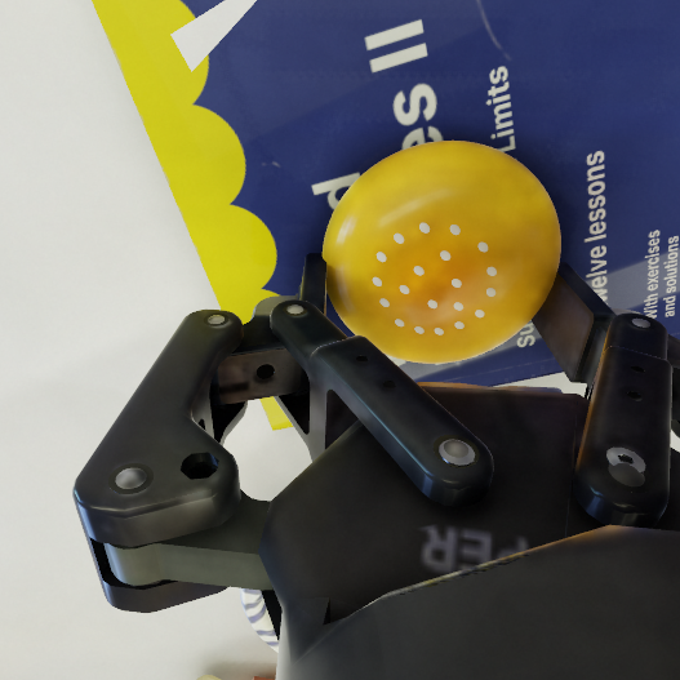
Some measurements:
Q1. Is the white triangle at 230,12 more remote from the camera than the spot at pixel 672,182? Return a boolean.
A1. False

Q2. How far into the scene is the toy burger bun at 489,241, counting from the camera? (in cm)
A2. Around 13.8cm.

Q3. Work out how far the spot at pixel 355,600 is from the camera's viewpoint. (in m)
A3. Around 0.064m.

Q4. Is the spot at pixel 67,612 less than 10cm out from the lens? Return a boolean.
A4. False

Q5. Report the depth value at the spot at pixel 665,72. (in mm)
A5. Around 137mm.

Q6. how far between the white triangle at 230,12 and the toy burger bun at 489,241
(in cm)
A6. Around 9.2cm.

